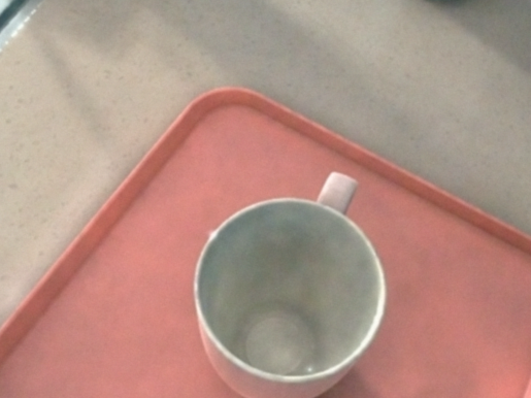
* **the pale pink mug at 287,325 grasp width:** 8 centimetres
